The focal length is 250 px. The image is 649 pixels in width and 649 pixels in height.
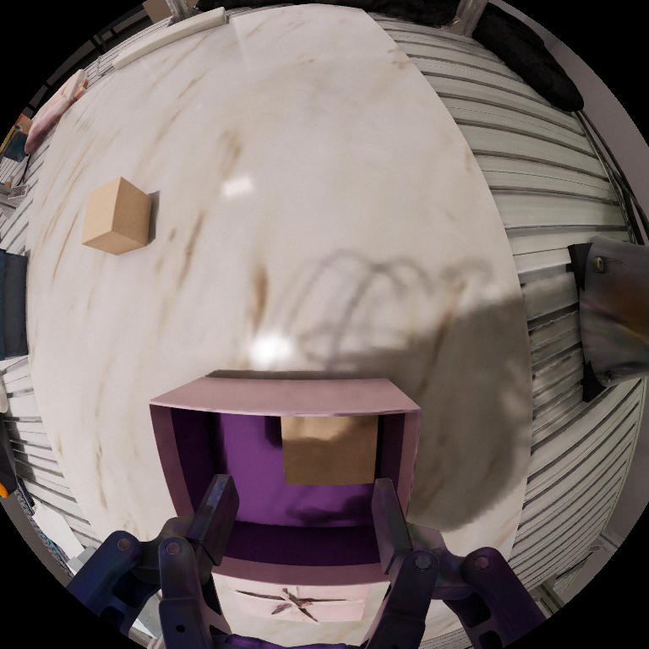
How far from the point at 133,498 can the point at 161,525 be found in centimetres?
4.4

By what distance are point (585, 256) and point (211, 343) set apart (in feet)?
1.29

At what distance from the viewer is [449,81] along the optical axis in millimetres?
183

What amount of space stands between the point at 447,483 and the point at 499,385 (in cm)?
9.9

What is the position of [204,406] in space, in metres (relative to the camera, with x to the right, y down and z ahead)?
(-0.060, 0.040, 0.112)

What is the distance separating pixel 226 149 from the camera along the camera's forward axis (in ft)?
0.58

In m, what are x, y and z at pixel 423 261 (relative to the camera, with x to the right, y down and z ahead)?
(0.075, -0.048, 0.179)

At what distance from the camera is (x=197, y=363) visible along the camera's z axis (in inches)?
7.05

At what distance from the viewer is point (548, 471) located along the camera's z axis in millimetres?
185

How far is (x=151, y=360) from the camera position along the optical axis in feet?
0.59

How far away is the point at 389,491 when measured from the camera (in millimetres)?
82

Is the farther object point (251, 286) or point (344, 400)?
point (251, 286)

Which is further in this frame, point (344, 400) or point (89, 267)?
point (89, 267)

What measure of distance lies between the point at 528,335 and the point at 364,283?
16.1 centimetres

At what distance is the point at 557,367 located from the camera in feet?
0.61

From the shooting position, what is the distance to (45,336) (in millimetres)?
179
